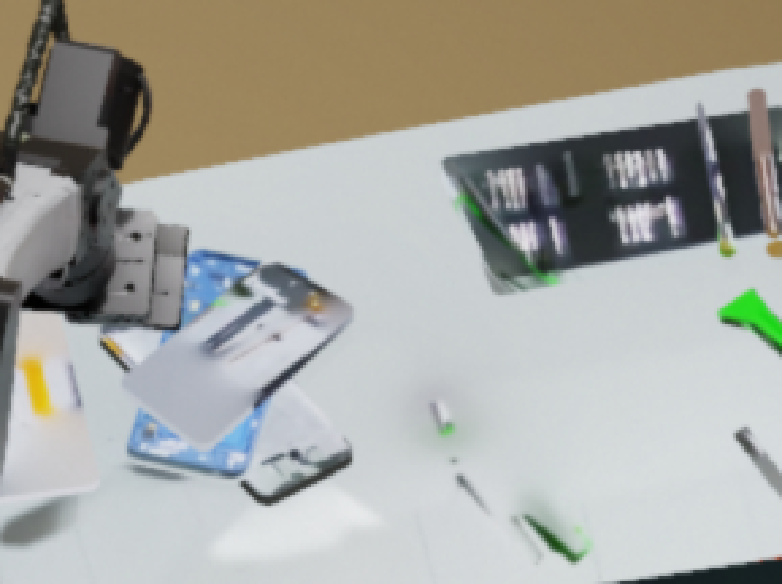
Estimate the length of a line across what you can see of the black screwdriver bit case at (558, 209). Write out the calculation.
Real span ≈ 15.7 cm
Opposite edges: (462, 228), (708, 181)
Apparent span = √((708 − 462)² + (228 − 181)²) = 250 px
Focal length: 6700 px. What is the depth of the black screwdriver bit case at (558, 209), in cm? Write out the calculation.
Distance from the camera = focal length × real span / apparent span = 6700 × 15.7 / 250 = 420.8 cm
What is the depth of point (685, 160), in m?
4.15
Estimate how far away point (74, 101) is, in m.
3.80
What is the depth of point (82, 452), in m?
4.02
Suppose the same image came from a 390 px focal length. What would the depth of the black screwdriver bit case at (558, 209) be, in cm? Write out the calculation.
Distance from the camera = focal length × real span / apparent span = 390 × 15.7 / 250 = 24.5 cm
